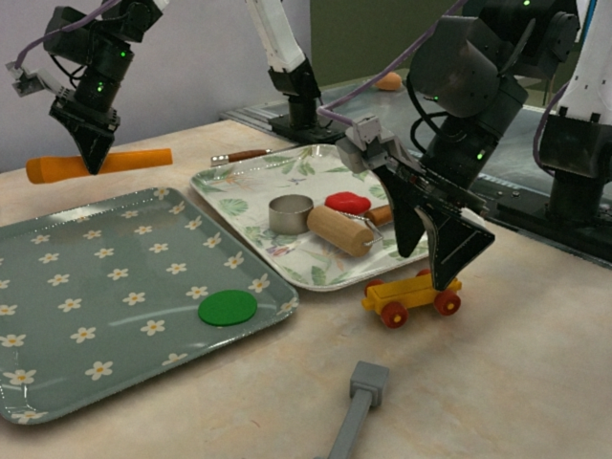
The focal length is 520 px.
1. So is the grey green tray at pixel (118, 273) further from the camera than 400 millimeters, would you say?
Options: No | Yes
Yes
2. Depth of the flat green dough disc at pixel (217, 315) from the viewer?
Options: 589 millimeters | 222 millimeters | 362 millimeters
589 millimeters
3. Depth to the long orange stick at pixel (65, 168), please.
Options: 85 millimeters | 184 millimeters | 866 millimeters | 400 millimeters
866 millimeters
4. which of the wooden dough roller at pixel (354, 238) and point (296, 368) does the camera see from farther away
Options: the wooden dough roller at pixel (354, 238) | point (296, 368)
the wooden dough roller at pixel (354, 238)
